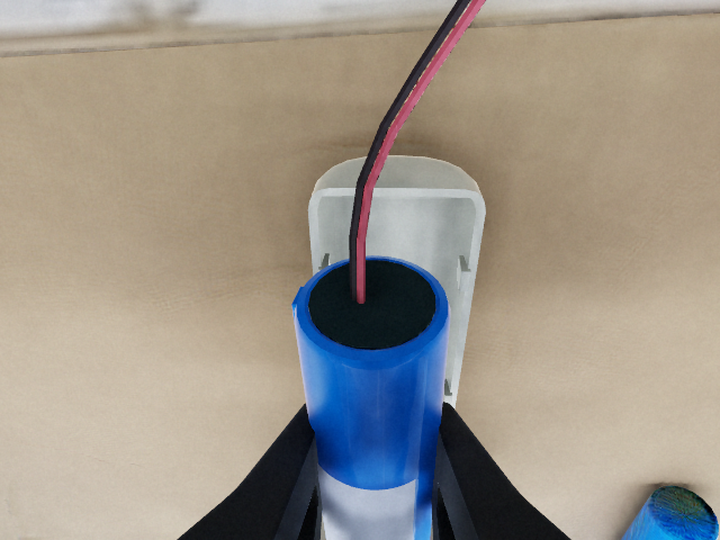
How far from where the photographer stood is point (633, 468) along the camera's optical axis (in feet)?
0.649

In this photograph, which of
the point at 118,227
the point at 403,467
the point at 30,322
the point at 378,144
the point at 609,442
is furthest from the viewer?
the point at 609,442

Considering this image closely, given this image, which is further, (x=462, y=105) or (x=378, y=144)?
(x=462, y=105)

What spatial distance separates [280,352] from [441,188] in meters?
0.085

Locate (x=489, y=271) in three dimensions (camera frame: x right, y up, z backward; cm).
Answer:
(3.1, 0.0, -14.4)

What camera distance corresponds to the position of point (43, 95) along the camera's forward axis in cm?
11.8

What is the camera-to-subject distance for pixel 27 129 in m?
0.124

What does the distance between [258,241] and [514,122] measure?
0.063 meters

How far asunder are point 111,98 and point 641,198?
11.3cm

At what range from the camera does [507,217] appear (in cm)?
13.4

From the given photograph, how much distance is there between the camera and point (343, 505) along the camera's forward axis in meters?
0.100

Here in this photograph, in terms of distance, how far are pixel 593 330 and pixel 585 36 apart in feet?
0.257

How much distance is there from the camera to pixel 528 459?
19.7cm

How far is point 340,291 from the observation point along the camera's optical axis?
8.5 cm

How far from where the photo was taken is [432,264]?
0.399 ft

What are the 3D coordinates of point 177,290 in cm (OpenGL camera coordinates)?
(-4.7, -0.5, -15.2)

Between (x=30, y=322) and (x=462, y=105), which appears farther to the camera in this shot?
(x=30, y=322)
